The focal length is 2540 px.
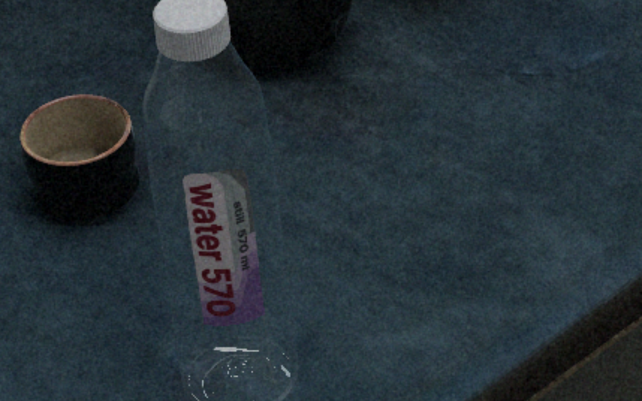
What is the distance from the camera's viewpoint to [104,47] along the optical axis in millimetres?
1392

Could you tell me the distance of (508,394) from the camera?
46.67 inches

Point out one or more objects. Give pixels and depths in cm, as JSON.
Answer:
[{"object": "clear plastic water bottle", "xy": [204, 235], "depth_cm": 109.1}, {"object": "small black cup", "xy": [72, 150], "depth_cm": 131.5}]

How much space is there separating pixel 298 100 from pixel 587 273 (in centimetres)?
20.2

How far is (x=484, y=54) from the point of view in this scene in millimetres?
1361

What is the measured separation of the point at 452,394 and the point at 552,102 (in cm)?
21.7

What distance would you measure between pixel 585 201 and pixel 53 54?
1.035ft

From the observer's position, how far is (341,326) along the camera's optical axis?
47.62 inches

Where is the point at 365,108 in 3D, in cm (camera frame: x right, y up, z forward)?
(2.4, 4.8, 133.3)

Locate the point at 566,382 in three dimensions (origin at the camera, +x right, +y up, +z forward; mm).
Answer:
(212, -157, 2214)

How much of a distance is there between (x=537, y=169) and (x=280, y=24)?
16.0 centimetres

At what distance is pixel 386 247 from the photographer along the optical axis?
1250 millimetres

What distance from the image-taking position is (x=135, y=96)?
1.36m

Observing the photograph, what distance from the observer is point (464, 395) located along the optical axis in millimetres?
1170

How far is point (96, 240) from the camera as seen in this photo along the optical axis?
1.27 m
